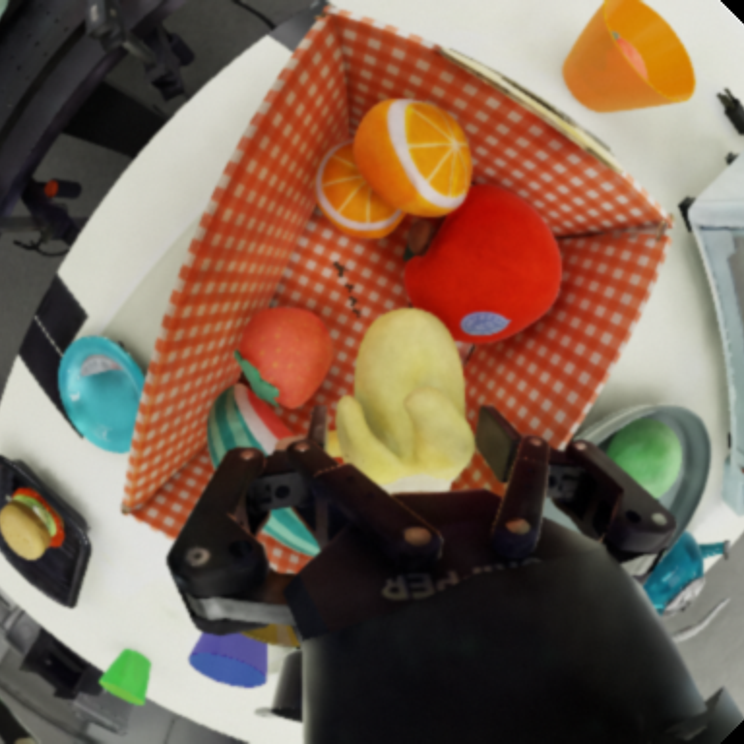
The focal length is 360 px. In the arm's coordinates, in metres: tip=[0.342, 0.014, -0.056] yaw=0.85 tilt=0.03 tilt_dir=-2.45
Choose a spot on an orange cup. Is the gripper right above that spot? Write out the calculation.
Orange cup: pixel (620, 88)
Spot straight below the gripper: (396, 398)
Offset right in the image ≈ 0.131 m
Offset up in the image ≈ 0.201 m
Image right, in the arm's axes = (cos(yaw), sin(yaw)) = (cos(0.85), sin(0.85)) = (0.660, 0.751)
Image up, in the arm's axes = (-sin(yaw), cos(yaw)) = (-0.751, 0.660)
Move = offset right * image right + offset up * image up = 0.131 * (0.660, 0.751) + 0.201 * (-0.751, 0.660) = (-0.064, 0.231) m
New position = tip + move = (0.342, 0.014) + (-0.064, 0.231) = (0.278, 0.245) m
Distance to move = sqrt((-0.064)^2 + 0.231^2) = 0.240 m
Lined up (within 0.02 m)? 0.240 >= 0.02, so no
